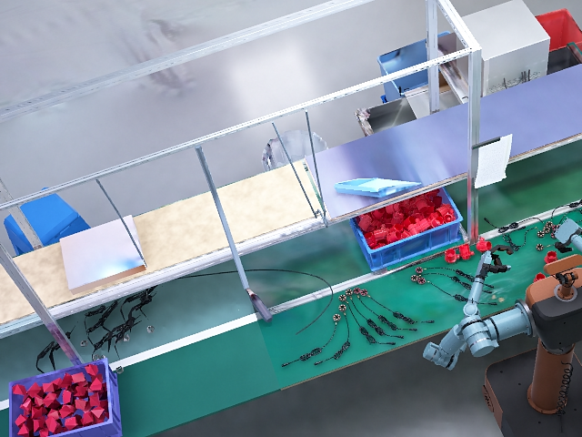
the spot at (x=499, y=378) z distance from camera - 460 cm
the light blue bin at (x=374, y=189) z distance from camera - 410 cm
the spot at (x=245, y=391) depth - 425 cm
the spot at (x=461, y=316) distance to camera - 431 cm
the spot at (x=525, y=386) depth value - 455 cm
